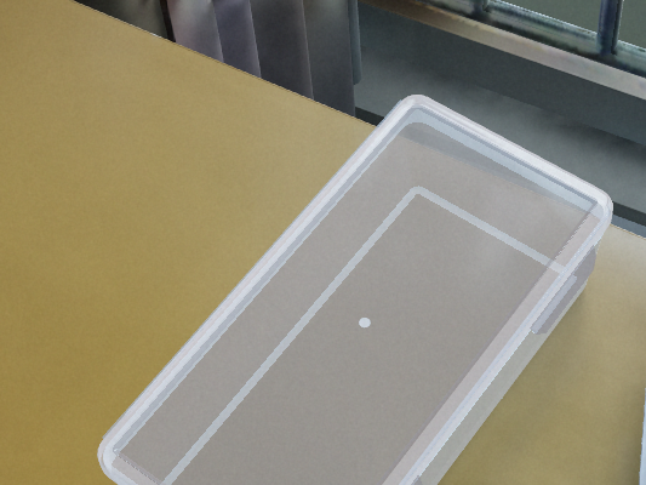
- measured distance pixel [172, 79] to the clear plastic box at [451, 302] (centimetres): 20
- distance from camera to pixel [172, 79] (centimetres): 65
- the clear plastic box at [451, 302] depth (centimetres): 52
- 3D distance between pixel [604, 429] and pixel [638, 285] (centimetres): 6
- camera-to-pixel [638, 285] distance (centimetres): 58
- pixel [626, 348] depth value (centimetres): 57
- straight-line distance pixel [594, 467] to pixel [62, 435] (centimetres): 20
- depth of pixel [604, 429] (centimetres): 55
